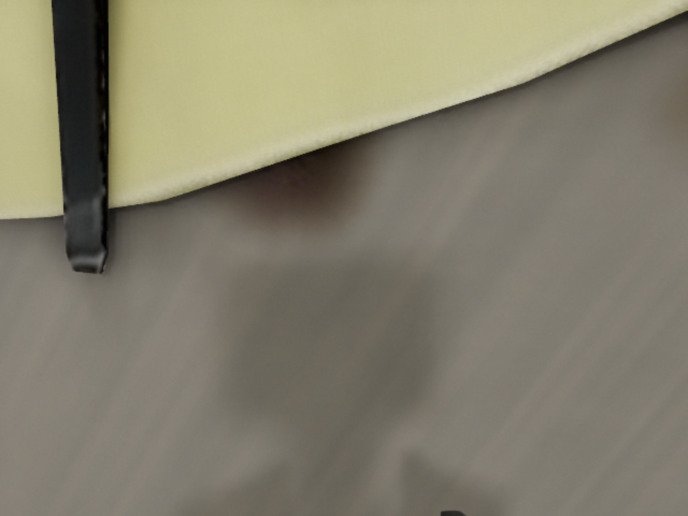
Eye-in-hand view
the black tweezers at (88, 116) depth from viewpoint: 134 millimeters.
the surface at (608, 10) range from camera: 128 millimeters.
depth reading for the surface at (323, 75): 135 millimeters.
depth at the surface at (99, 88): 132 millimeters.
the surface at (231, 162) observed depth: 140 millimeters.
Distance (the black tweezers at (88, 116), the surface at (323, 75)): 43 millimeters.
